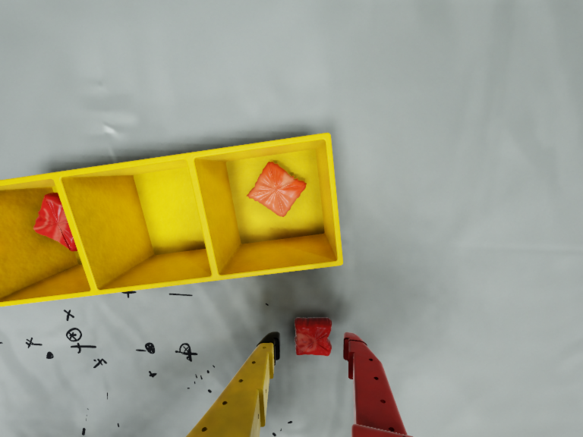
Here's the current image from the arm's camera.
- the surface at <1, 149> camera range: 12 cm
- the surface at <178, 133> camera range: 12 cm
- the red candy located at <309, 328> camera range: 13 cm
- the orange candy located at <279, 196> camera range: 11 cm
